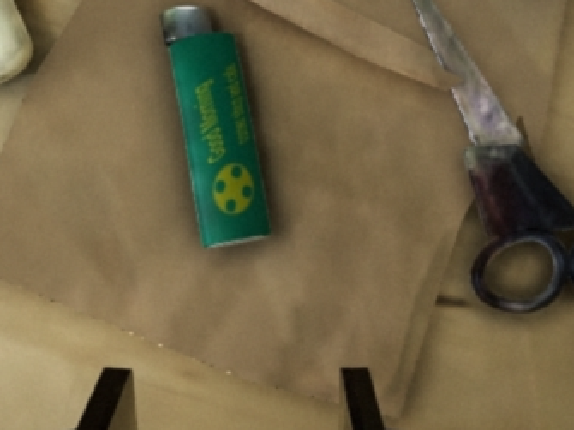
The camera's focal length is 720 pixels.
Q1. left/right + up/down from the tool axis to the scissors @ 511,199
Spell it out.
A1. right ninety-five millimetres; up twenty-seven millimetres

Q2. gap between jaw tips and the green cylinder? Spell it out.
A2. one hundred twelve millimetres

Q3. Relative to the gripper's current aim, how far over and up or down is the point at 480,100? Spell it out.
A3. right eighty-five millimetres; up fifty-nine millimetres

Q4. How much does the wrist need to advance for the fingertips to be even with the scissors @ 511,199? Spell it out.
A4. eighty-six millimetres

